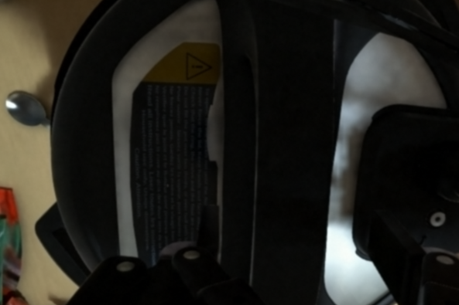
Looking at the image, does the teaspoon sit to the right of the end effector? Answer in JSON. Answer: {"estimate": false}
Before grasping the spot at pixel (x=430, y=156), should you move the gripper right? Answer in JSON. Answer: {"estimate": true}
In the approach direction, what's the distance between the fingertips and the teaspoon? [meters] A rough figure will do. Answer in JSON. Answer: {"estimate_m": 0.32}
